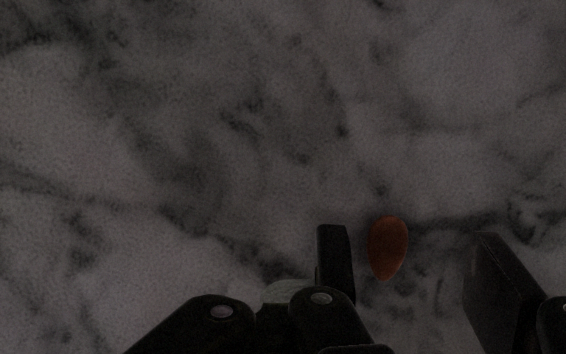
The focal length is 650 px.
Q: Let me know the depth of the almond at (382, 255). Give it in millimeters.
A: 173
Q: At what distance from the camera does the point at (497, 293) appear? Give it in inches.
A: 5.5
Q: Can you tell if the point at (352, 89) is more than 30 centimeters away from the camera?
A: No
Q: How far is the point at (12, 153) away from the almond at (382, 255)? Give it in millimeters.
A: 104
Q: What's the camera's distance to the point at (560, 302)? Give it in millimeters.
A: 121
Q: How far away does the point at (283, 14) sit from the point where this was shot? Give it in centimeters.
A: 16.2
